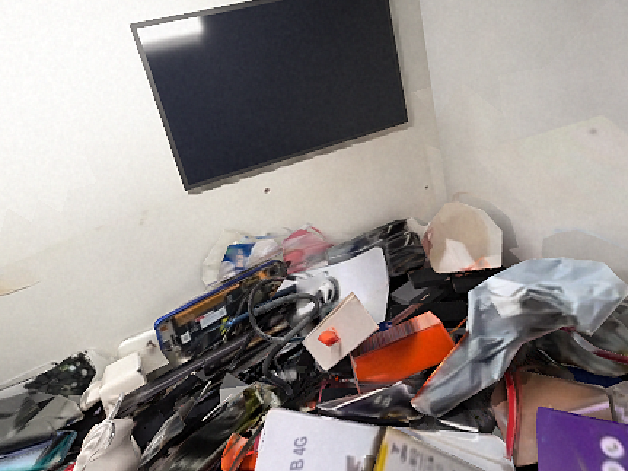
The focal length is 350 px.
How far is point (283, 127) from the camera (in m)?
0.416
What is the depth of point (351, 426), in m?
0.250
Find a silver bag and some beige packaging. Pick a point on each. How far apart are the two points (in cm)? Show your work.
Silver bag: pixel (561, 293), depth ≈ 25.5 cm
Beige packaging: pixel (474, 234), depth ≈ 39.4 cm
Gap in the image plane ≈ 3.1 cm
Depth gap = 39.4 − 25.5 = 13.9 cm
Total distance = √(gap in the image plane² + depth gap²) = √(3.1² + 13.9²) = 14.2 cm
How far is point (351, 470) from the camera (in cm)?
22.9
